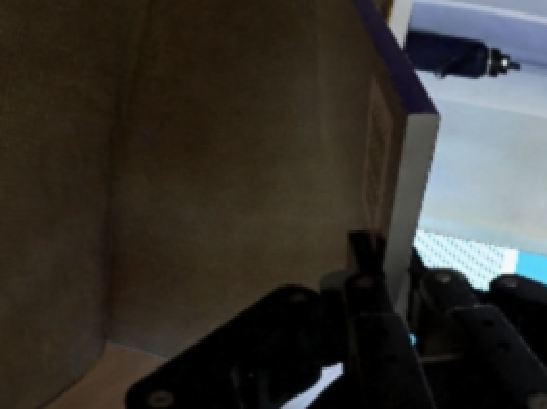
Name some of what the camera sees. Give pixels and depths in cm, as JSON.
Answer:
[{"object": "dark blue water bottle", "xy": [454, 61], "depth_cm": 92.0}, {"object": "blue booklet", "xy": [385, 156], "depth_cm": 12.4}]

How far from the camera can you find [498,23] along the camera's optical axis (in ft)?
5.15

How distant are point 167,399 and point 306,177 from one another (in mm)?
444

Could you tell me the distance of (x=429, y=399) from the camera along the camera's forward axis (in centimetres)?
7.3

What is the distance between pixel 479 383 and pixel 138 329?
48.1cm

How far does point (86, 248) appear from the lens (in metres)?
0.47

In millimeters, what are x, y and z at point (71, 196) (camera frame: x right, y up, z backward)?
(-193, 8, -424)

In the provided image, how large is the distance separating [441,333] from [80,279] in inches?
16.79

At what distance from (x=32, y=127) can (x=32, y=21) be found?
0.289ft

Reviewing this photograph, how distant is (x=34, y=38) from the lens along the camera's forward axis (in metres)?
0.34

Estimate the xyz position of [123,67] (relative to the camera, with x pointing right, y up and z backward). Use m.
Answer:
(-0.163, 0.149, -0.482)

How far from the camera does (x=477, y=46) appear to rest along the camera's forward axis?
91.7 centimetres

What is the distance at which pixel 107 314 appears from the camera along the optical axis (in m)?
0.52

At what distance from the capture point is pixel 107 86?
46.5 centimetres

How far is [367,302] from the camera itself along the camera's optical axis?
0.11 m
